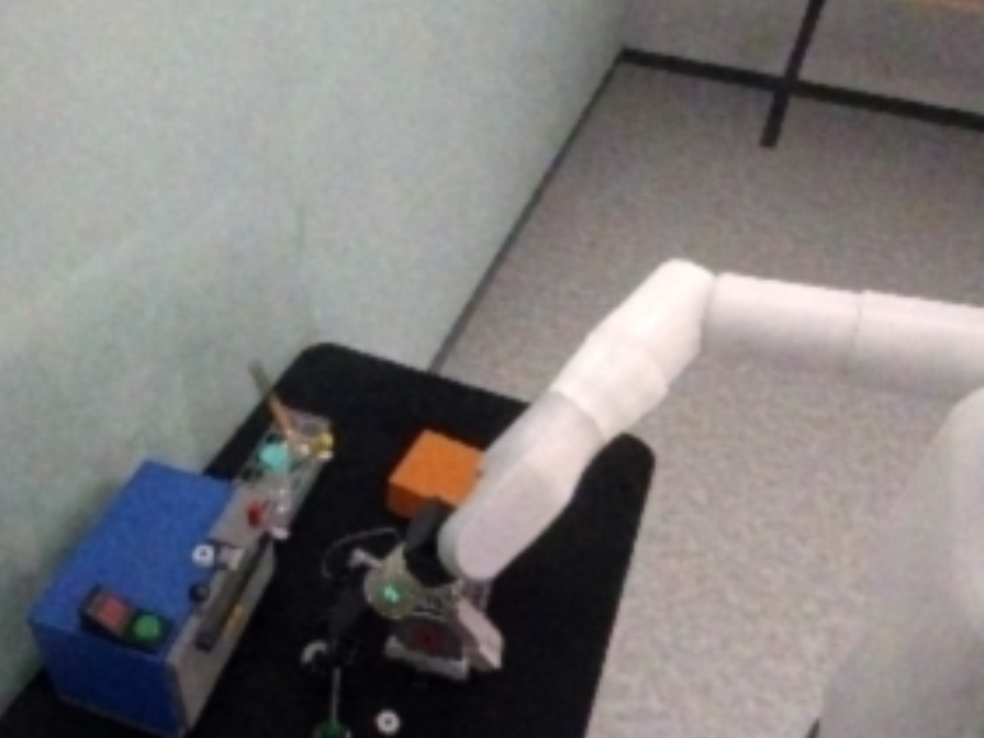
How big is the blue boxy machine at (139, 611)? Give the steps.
True size ~ 27.9 cm
Opposite edges: (91, 709), (208, 475)
Apparent size = sqrt((208 - 91)**2 + (709 - 475)**2) = 262 px
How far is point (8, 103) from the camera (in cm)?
69.7
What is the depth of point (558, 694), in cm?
97.1
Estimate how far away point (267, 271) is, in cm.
125.2
